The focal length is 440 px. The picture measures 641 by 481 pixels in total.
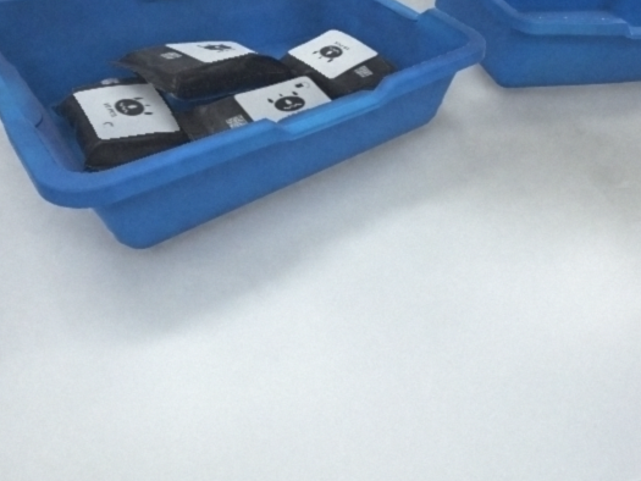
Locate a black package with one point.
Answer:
(156, 64)

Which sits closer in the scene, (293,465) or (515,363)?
(293,465)

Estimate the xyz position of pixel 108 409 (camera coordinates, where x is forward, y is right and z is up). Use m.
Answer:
(0.227, -0.101, -0.082)

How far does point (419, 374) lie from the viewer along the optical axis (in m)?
0.239

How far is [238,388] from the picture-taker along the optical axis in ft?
0.766

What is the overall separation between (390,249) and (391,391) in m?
0.097

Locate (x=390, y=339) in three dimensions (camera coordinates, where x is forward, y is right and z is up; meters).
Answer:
(0.252, 0.041, -0.057)

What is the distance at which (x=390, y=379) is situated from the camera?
237 millimetres

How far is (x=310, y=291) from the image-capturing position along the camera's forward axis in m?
0.273

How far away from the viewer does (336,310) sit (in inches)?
10.41

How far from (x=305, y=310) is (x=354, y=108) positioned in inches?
5.15

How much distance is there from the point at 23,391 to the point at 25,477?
1.65 inches

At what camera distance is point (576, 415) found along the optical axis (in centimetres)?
22.4

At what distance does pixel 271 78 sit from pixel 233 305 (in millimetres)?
211

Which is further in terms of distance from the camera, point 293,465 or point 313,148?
point 313,148

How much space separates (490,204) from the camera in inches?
12.88

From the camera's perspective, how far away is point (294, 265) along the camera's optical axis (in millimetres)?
286

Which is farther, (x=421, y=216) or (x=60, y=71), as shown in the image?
(x=60, y=71)
